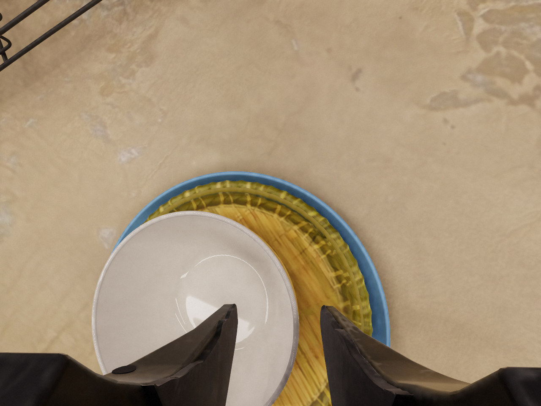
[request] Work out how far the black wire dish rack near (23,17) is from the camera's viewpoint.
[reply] 236 millimeters.
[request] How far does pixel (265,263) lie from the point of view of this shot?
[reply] Close to 207 millimeters.
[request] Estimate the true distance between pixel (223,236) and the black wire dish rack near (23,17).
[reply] Roughly 218 millimeters in a straight line.
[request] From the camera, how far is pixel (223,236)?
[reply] Estimated at 209 millimeters.
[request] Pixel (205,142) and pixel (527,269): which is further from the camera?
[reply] Probably pixel (205,142).
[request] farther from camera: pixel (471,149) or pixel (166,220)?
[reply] It's pixel (471,149).
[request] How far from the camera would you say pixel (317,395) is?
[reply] 201 millimeters or so.
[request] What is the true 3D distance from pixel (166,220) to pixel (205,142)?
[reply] It comes to 98 millimeters.
